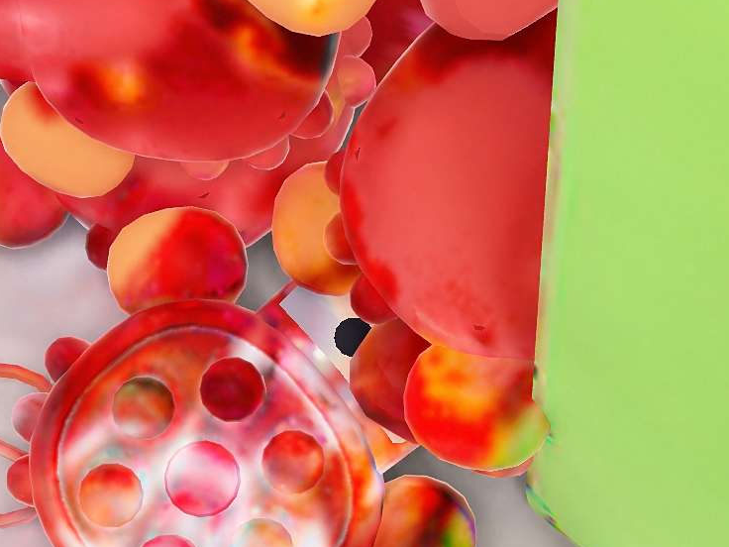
Which of the two, pixel (150, 370) or pixel (658, 419), is further from the camera?
Looks like pixel (150, 370).
What's the camera's distance to pixel (516, 367) (cm)? Roughly is fine.
I'd say 40 centimeters.
Compare pixel (456, 439) with pixel (624, 270): which one is closer to the camera?
Pixel (624, 270) sits closer.
